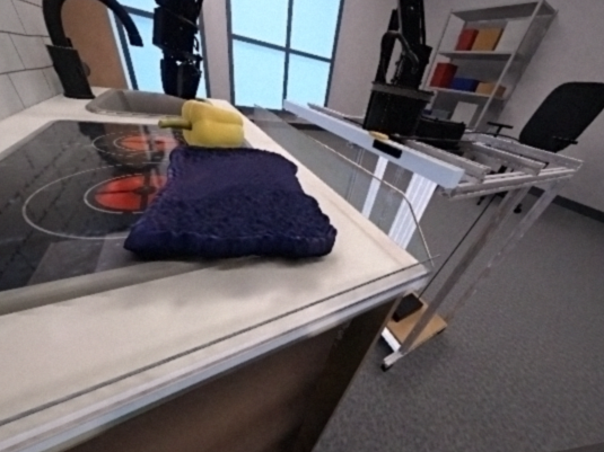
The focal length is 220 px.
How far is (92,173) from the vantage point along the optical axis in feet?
0.568

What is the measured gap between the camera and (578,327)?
0.912m

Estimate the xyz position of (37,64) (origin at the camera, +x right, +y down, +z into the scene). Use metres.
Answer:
(-0.365, -0.230, 0.335)

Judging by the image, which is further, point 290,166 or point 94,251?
point 290,166

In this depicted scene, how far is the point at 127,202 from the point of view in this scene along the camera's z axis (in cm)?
14.7

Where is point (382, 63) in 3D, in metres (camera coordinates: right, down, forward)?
(0.122, -0.242, 0.300)

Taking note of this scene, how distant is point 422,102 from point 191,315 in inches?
14.43

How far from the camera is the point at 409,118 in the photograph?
30.6 centimetres

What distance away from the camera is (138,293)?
10.1 cm

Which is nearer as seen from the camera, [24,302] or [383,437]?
[24,302]

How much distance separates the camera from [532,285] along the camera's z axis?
43.69 inches

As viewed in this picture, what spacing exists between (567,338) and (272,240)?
4.875ft

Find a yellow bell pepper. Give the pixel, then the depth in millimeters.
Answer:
(219, 124), 228 millimeters

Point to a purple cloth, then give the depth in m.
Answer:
(218, 222), 0.124 m

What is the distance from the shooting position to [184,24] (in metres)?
0.334

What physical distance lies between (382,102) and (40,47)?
1.671 feet

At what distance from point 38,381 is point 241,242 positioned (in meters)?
0.071

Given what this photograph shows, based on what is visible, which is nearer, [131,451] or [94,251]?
[94,251]

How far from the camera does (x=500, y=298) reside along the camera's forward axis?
1.015 m
